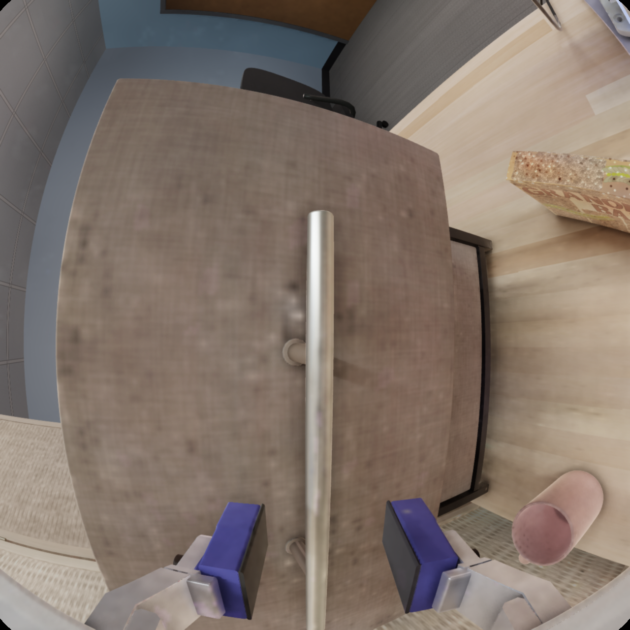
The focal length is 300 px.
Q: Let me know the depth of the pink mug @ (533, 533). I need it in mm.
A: 211 mm
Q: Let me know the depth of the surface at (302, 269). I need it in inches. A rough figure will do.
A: 5 in
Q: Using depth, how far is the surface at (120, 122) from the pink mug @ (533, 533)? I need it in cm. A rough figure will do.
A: 48 cm
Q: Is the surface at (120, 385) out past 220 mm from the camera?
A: no
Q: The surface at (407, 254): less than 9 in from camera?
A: yes
